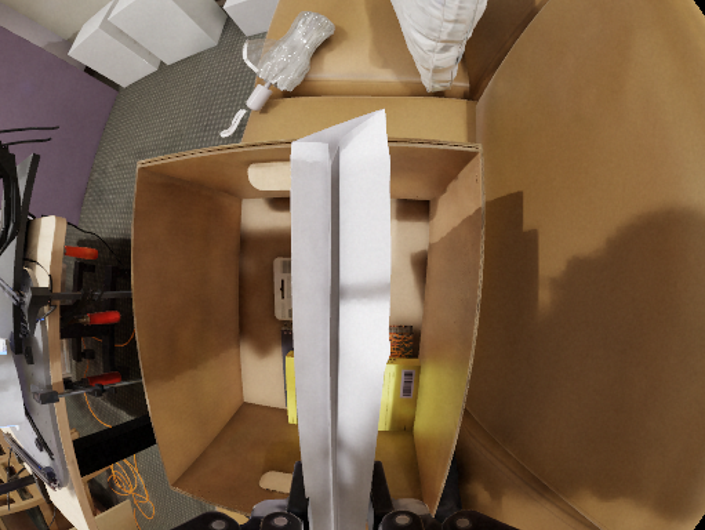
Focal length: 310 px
How far away does the white sign @ x=340, y=318 sit from the point where this was shot?

98 millimetres

Pixel x=563, y=116 and pixel x=377, y=367: distance?

333 millimetres

How far is the clear folded umbrella @ x=293, y=64 to the white rectangular block @ x=169, y=18?

1191 millimetres

Give me the range from the camera to the clear folded umbrella @ x=293, y=64.

503 millimetres

In this image, which is closer: pixel x=284, y=297 or pixel x=537, y=123?

pixel x=537, y=123

depth from camera for the white rectangular block @ x=169, y=18

954 millimetres

What is the Euclidean distance between pixel x=83, y=501 and the white sign @ x=340, y=318?

697 millimetres

